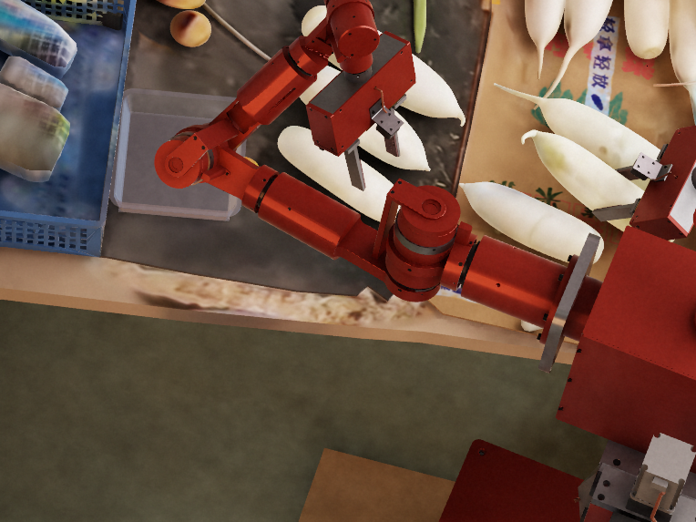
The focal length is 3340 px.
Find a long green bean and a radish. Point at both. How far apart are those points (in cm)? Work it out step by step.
Long green bean: at (420, 2), depth ≈ 467.7 cm
Radish: at (614, 190), depth ≈ 446.1 cm
Gap across the image ≈ 37.1 cm
Depth gap = 467.7 - 446.1 = 21.6 cm
Straight-line distance = √(gap across the image² + depth gap²) = √(37.1² + 21.6²) = 42.9 cm
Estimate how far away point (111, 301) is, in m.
4.40
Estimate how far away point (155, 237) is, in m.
4.45
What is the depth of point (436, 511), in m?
5.23
